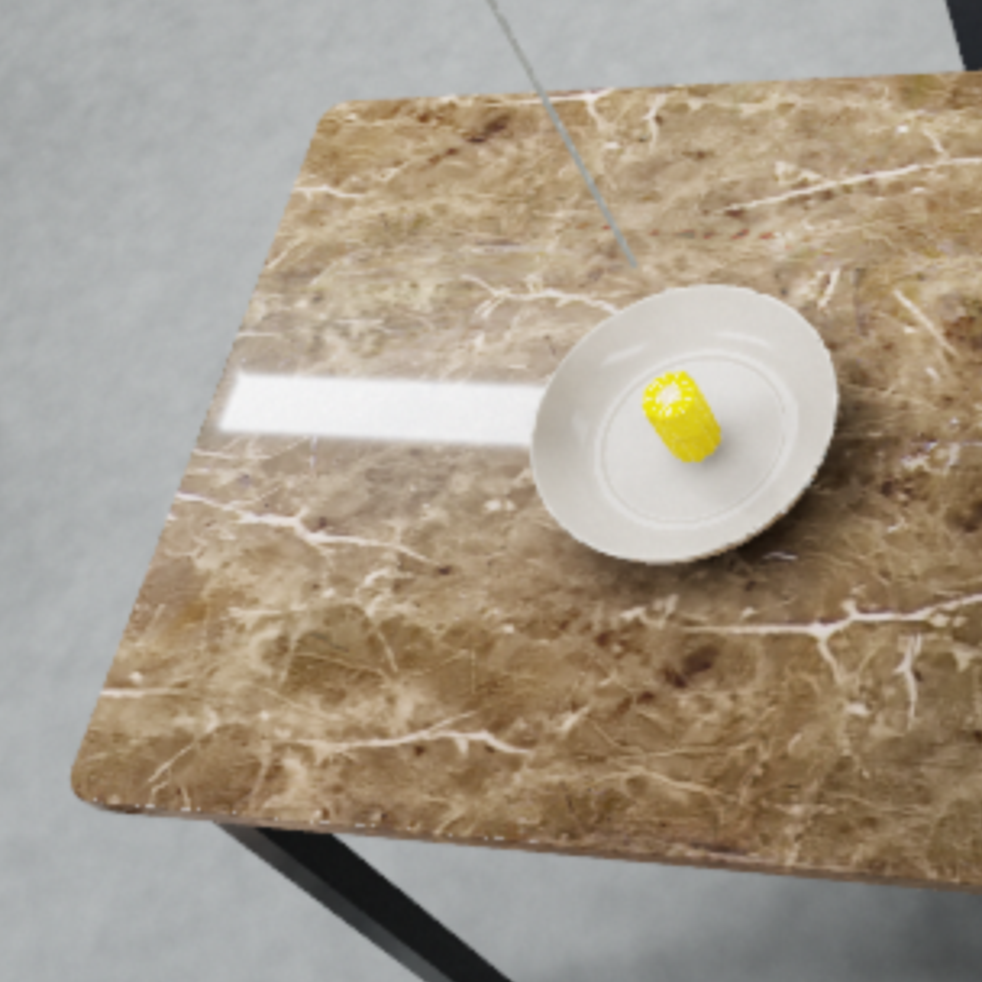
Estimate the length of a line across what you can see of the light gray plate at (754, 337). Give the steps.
Physical size ≈ 24.5 cm
Edges: (532, 423), (833, 423)
Apparent size = 833 − 532 = 301 px
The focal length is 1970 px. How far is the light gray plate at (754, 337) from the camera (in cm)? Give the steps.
Depth = focal length × physical size / apparent size = 1970 × 24.5 / 301 = 160.3 cm
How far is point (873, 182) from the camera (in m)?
1.66
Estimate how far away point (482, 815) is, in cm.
141.6
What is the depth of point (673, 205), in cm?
170.5
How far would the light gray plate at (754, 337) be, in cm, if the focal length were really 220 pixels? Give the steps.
Depth = focal length × physical size / apparent size = 220 × 24.5 / 301 = 17.9 cm
